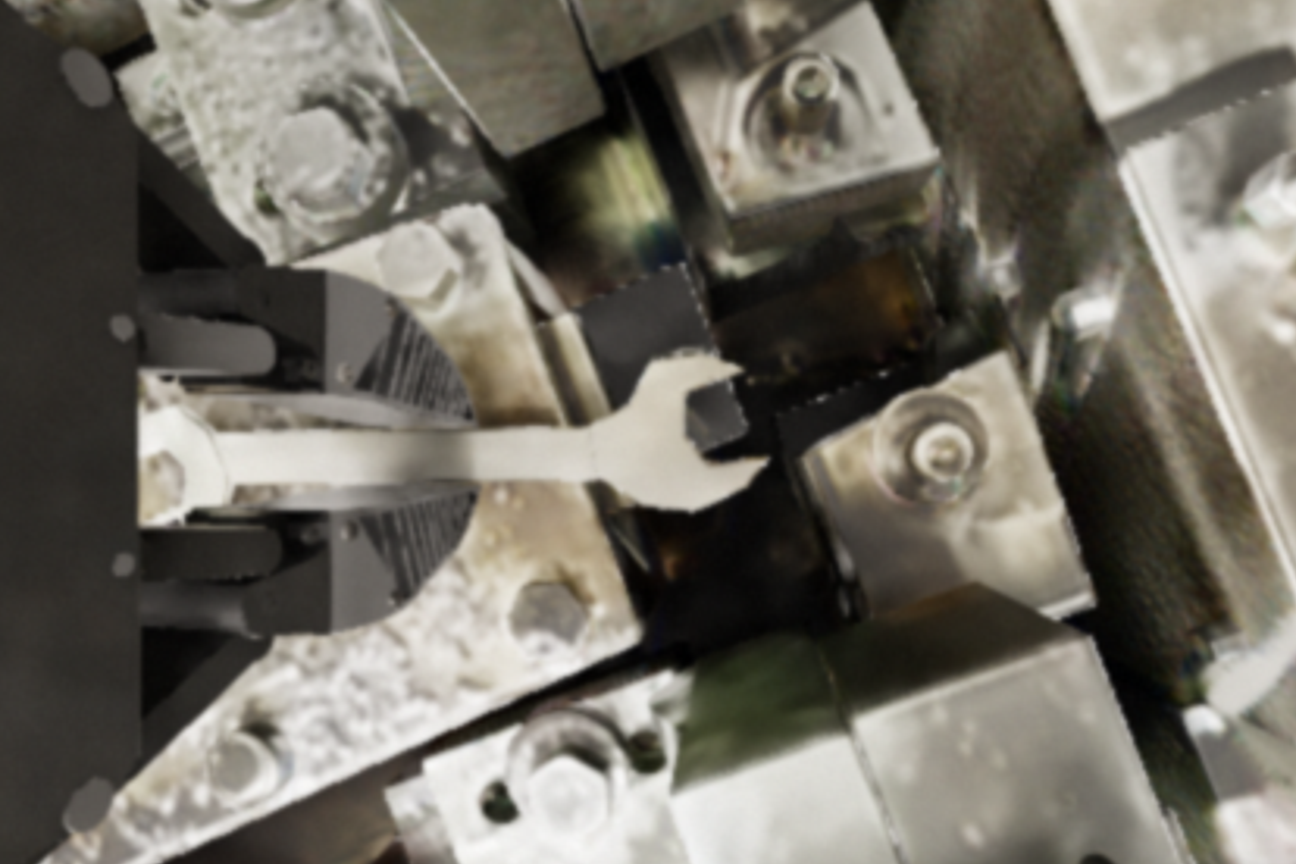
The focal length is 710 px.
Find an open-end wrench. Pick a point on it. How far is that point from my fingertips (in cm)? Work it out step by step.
Where the fingertips would meet: at (430, 455), depth ≈ 18.6 cm
Open-end wrench: at (674, 474), depth ≈ 17.6 cm
Forward = object depth − fingertip depth = 17.6 − 18.6 = -1.0 cm
Right of the fingertips ≈ 6.4 cm
Down from the fingertips ≈ 0.5 cm
Distance = √(forward² + right² + down²) = √((-1.0)² + 6.4² + 0.5²) = 6.5 cm
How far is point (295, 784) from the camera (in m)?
0.202
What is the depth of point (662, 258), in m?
0.300
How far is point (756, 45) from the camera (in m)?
0.202
